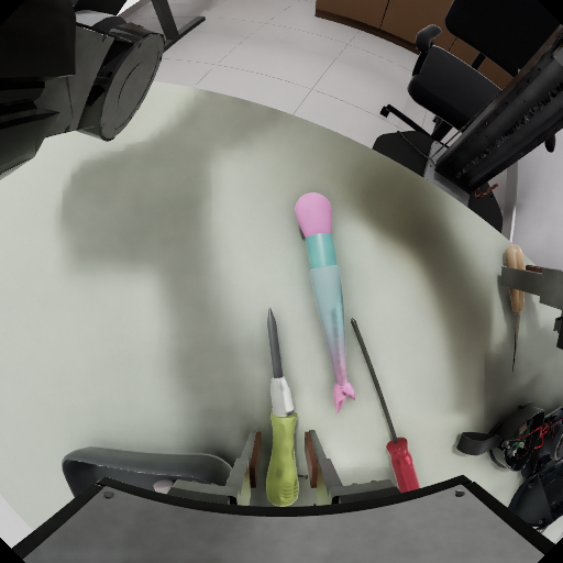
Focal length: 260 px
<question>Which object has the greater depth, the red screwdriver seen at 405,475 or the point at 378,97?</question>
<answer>Probably the point at 378,97.</answer>
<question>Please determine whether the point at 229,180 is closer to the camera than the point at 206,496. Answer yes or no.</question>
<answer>no</answer>
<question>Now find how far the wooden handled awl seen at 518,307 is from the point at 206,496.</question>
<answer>Estimated: 26.0 cm.</answer>
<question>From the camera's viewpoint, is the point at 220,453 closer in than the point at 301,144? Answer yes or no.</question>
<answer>yes</answer>
